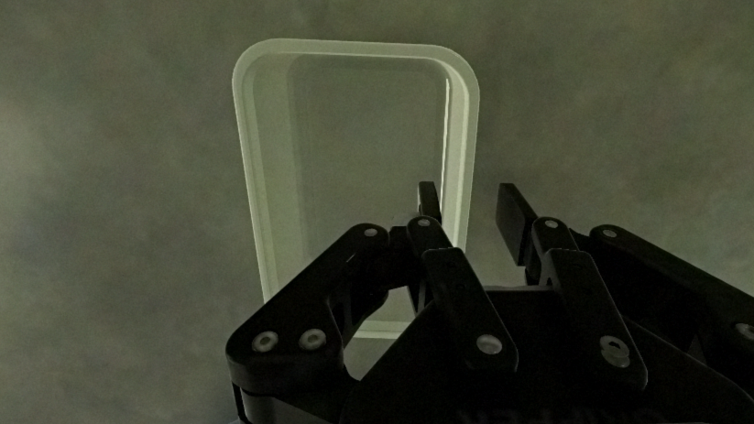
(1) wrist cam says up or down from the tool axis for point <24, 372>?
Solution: Down
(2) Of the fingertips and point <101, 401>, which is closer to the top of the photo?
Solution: The fingertips
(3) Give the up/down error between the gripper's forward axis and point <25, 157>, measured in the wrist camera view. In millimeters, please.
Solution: Up 6 mm
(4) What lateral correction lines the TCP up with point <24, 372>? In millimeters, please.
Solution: Left 322 mm
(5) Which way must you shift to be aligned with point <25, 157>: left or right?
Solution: Left
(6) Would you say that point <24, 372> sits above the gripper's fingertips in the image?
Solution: No
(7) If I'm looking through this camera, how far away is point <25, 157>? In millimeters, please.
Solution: Roughly 209 mm
